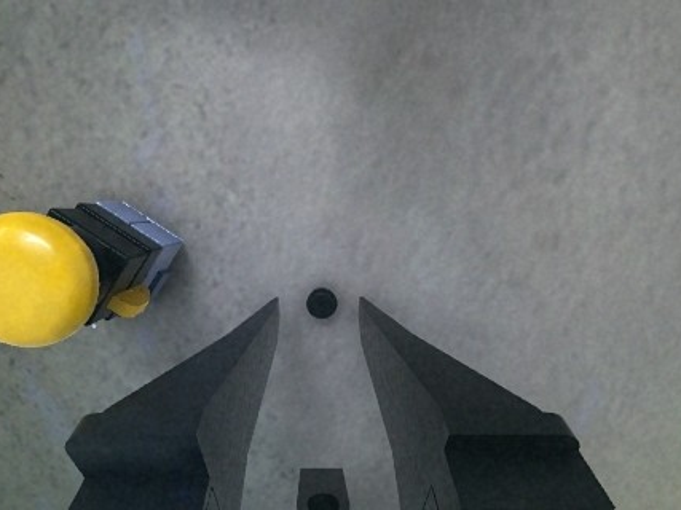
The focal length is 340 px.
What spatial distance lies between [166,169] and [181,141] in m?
0.01

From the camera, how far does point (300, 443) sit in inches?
6.90

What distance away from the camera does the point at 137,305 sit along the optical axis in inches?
4.91

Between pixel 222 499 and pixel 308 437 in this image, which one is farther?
pixel 308 437

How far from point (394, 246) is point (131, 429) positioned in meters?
0.13

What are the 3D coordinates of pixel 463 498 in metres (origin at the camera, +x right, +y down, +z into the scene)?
(0.023, 0.047, 0.068)

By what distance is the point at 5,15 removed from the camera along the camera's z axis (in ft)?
0.46

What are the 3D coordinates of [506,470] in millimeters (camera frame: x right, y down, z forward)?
(33, 44, 72)

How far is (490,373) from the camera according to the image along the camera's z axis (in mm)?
177

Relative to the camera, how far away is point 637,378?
0.18 metres

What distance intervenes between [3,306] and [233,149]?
0.334 ft

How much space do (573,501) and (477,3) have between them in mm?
179

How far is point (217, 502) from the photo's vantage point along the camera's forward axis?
0.274 feet

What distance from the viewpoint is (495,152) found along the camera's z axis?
16.3cm

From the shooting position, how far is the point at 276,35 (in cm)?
15.0

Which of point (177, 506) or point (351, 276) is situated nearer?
point (177, 506)
